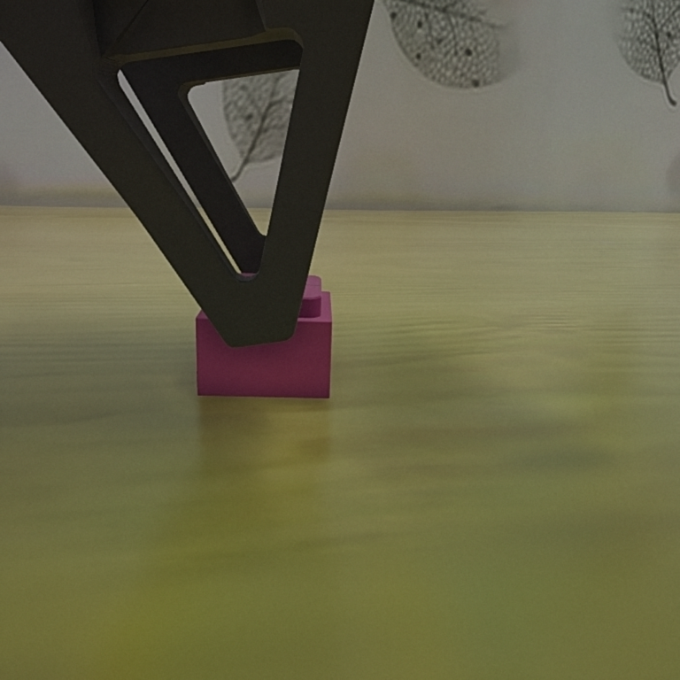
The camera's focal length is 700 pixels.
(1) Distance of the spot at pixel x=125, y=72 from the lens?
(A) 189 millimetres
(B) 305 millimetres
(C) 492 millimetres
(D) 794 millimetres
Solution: (A)
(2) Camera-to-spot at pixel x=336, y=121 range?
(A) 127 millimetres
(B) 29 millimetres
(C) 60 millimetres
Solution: (A)
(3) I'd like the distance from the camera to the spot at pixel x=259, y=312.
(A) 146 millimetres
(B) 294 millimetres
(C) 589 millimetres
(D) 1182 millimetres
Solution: (A)
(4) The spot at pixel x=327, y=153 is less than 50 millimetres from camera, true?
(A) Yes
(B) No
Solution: (B)
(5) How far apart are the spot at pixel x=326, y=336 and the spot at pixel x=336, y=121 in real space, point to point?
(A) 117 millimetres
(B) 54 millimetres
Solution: (B)
